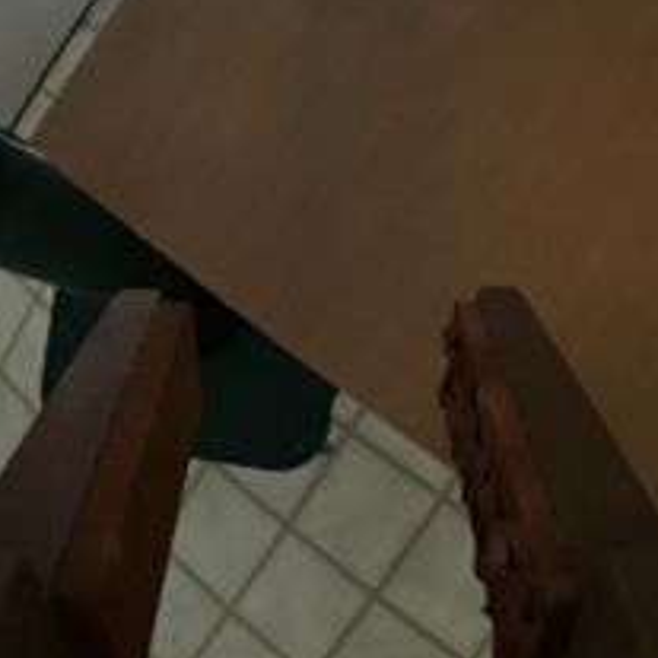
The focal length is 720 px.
Prompt: Seen from the camera, which is farther off, the spot at pixel 217,427 or the spot at pixel 30,522?
A: the spot at pixel 30,522
B: the spot at pixel 217,427
Response: B: the spot at pixel 217,427

Prompt: Compute the depth of the spot at pixel 309,379 in camera coordinates.
A: 41 cm
B: 91 cm
C: 61 cm
Response: B: 91 cm

Prompt: Please compute the straight-line distance between the spot at pixel 309,379 and the spot at pixel 217,427.
A: 15 cm
B: 28 cm
Response: A: 15 cm

